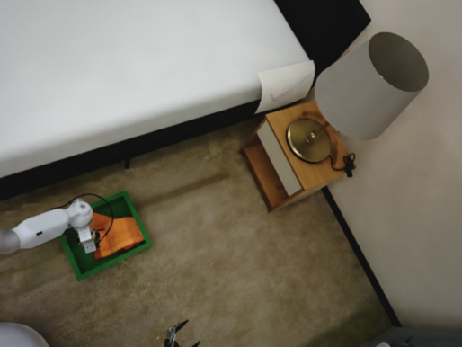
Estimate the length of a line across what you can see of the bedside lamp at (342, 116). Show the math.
Actual size: about 63.3 cm
Edges: (305, 162), (406, 39)
Size in the image = sqrt((406 - 305)^2 + (162 - 39)^2) = 159 px
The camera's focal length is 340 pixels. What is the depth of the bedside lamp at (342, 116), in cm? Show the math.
Depth = focal length * actual size / size in the image = 340 * 63.3 / 159 = 135.4 cm
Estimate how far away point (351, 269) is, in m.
1.962
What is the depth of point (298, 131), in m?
1.606
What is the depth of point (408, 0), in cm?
129.5
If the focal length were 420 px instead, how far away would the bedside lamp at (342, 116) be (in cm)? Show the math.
Depth = focal length * actual size / size in the image = 420 * 63.3 / 159 = 167.2 cm
